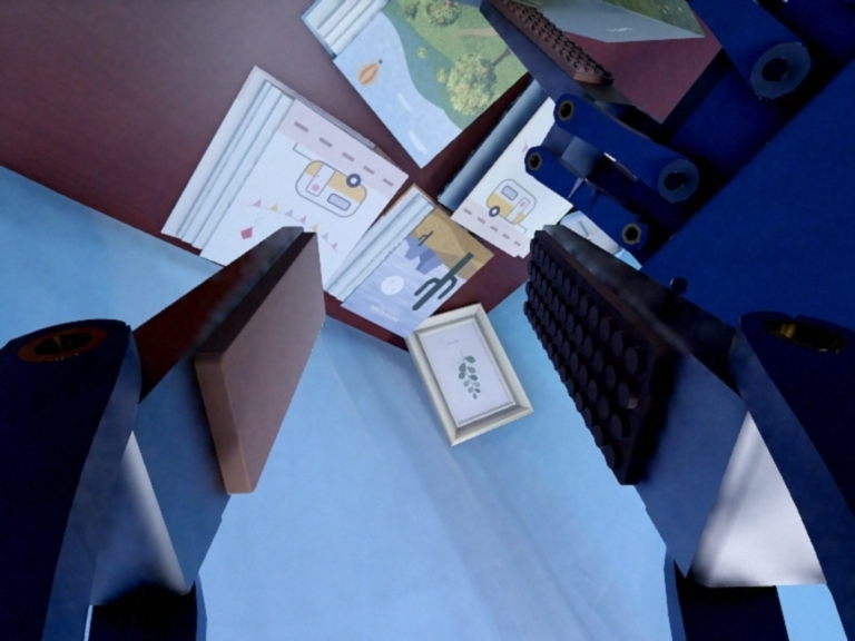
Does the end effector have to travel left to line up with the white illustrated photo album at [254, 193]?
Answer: yes
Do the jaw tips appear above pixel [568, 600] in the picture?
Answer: yes
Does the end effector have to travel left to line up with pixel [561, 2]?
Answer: no
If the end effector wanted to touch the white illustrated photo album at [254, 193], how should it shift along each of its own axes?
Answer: left 14.6 cm, down 3.6 cm, forward 32.8 cm
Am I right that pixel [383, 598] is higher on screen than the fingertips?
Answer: no
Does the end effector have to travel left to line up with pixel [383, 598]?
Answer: yes
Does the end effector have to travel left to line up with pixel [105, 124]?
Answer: yes
